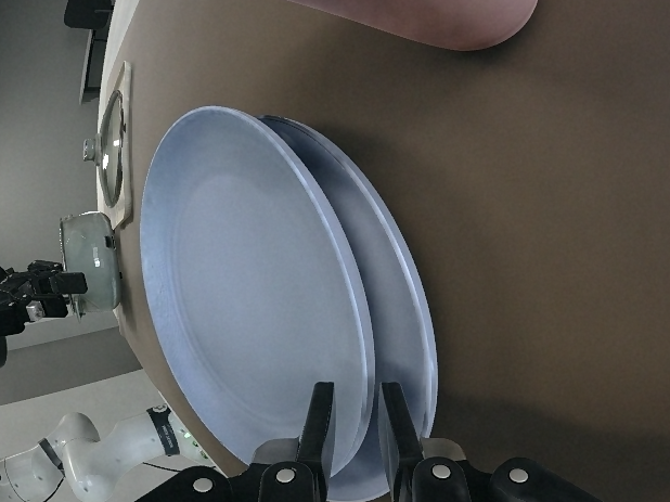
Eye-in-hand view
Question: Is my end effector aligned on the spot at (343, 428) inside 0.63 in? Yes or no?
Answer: No

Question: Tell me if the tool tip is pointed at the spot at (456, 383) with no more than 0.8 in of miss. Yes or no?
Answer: No

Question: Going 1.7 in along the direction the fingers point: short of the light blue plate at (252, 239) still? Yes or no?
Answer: Yes

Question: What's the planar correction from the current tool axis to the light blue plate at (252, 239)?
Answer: 2.0 in to the left, then 1.8 in up

